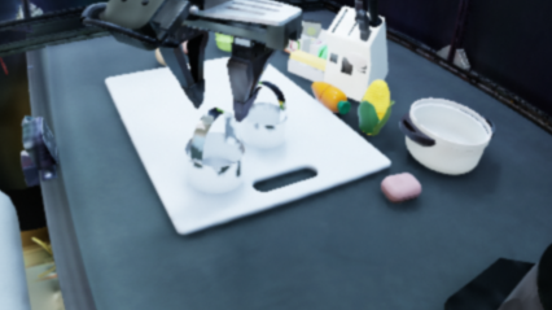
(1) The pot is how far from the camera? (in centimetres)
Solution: 45.7
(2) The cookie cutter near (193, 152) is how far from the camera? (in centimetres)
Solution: 41.7
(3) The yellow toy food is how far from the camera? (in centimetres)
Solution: 52.0
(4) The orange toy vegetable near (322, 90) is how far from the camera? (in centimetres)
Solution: 59.5
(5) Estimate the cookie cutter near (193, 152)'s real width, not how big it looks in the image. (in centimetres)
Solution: 6.6
